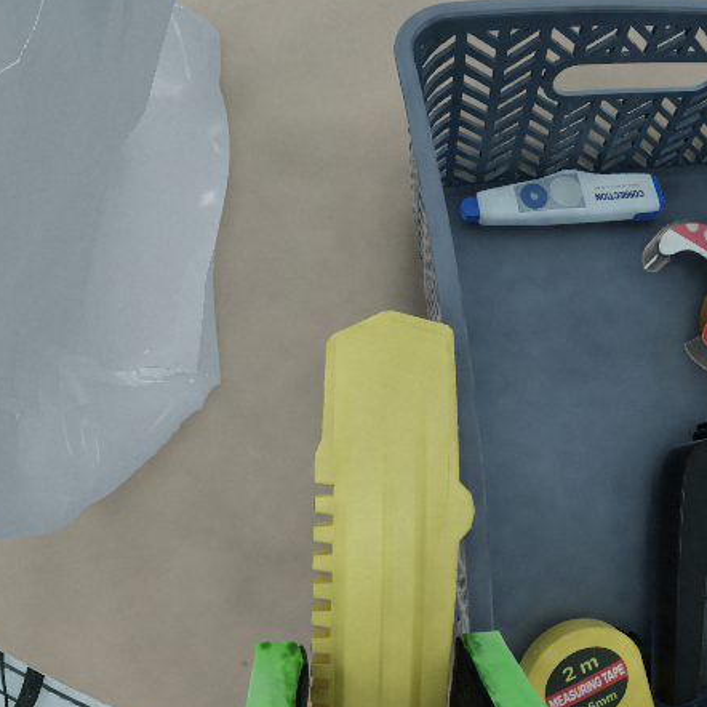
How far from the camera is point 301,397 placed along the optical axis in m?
0.272

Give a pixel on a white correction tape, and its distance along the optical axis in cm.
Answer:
(607, 195), 25.8 cm

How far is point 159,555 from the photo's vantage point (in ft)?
0.856

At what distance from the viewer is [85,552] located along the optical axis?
10.39 inches

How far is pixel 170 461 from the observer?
0.271 metres

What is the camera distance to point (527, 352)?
26.5 cm

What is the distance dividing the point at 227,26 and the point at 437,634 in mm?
370

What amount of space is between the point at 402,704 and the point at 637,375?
21.7 centimetres

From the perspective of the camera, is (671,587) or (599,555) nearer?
(671,587)

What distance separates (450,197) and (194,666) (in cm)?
27.0

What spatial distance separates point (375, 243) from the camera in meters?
0.286

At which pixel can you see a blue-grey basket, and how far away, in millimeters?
[565,472], 251 millimeters

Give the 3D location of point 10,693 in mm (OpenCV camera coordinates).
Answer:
(-280, 300, 367)

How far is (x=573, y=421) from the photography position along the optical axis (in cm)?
25.5

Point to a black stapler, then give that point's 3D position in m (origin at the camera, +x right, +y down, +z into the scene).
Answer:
(688, 546), at (0.144, 0.086, 0.210)

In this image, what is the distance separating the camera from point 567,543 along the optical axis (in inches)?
9.59

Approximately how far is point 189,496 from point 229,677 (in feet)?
0.307

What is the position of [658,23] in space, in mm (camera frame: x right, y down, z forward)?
(119, -121, 171)

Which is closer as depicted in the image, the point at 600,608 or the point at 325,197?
the point at 600,608

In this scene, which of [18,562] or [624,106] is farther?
[18,562]
